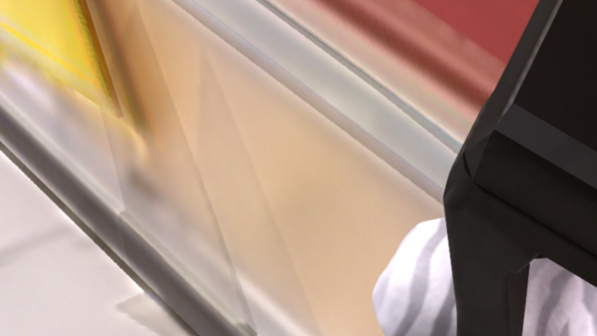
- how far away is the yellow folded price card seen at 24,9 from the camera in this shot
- ~32.1 inches
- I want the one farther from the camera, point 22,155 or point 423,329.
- point 22,155
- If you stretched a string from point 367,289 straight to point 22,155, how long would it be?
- ~11.6 inches
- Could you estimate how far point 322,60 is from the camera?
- ~28.0 inches
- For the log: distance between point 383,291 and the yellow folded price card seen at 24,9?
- ~19.1 inches
